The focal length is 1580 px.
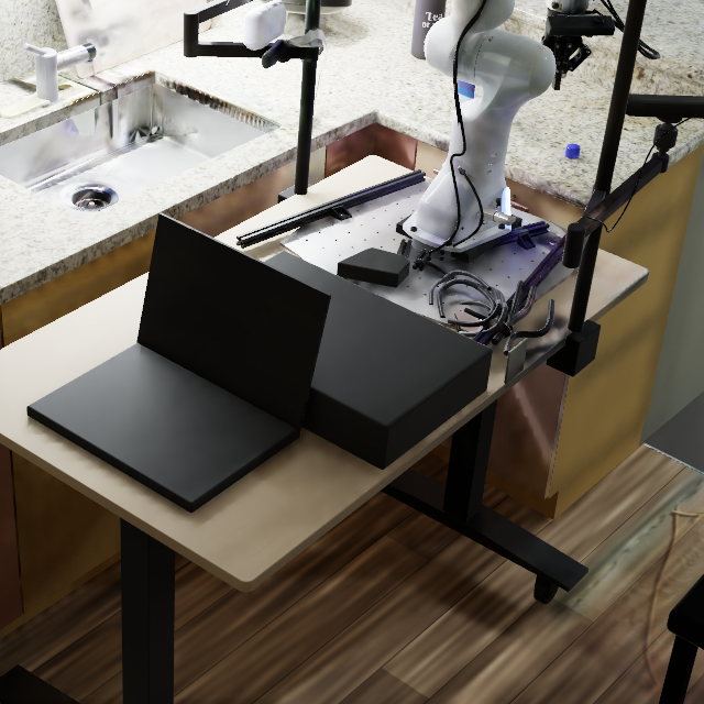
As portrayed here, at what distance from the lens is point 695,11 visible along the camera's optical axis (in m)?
3.728

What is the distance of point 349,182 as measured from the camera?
3.279 m

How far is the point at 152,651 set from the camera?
2658mm

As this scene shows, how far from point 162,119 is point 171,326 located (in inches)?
43.28

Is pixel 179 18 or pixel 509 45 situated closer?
pixel 509 45

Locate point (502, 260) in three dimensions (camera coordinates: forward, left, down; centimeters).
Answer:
(304.4, -28.9, -17.7)

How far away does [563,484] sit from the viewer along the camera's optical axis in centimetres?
372.0

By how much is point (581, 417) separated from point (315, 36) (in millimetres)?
1136

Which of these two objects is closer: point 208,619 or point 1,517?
point 1,517

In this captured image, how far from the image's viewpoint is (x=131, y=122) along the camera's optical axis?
11.750ft

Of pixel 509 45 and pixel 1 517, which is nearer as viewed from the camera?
pixel 509 45

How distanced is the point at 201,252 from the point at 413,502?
1.221 meters

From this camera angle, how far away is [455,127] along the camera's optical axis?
298.5 cm

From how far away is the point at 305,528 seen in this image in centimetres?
236.8

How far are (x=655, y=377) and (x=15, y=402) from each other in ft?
6.093

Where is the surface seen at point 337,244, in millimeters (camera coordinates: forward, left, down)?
(3051, 29, -207)

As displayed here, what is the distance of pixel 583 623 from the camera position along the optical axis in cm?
349.5
